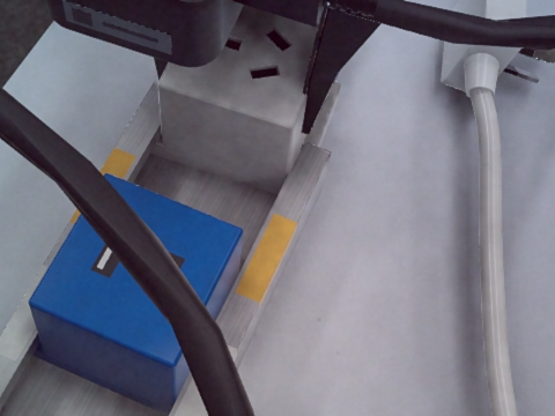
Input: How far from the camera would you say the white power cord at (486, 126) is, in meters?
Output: 0.35 meters.
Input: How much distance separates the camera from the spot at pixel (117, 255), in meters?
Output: 0.14 meters.
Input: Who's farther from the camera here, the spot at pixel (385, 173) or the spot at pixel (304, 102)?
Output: The spot at pixel (385, 173).
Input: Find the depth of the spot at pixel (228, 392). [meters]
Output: 0.14 meters.
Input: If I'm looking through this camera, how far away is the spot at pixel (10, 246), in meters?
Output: 0.34 meters.
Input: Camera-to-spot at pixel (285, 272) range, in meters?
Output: 0.35 meters.
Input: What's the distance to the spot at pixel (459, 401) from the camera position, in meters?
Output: 0.33 meters.
